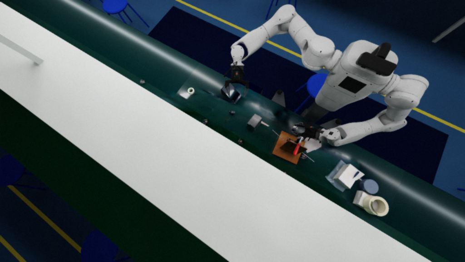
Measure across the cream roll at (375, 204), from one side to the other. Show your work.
Real size ≈ 10.6 cm
Opposite edges: (373, 214), (377, 196)
Size in the image = sqrt((377 - 373)^2 + (214 - 196)^2) = 18 px
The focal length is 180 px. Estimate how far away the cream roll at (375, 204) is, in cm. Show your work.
Depth = focal length * real size / size in the image = 180 * 10.6 / 18 = 106.0 cm
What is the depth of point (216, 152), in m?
0.730
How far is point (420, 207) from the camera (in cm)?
111.5
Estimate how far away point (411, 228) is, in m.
1.085
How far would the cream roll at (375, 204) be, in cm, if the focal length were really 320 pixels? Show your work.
Depth = focal length * real size / size in the image = 320 * 10.6 / 18 = 188.4 cm
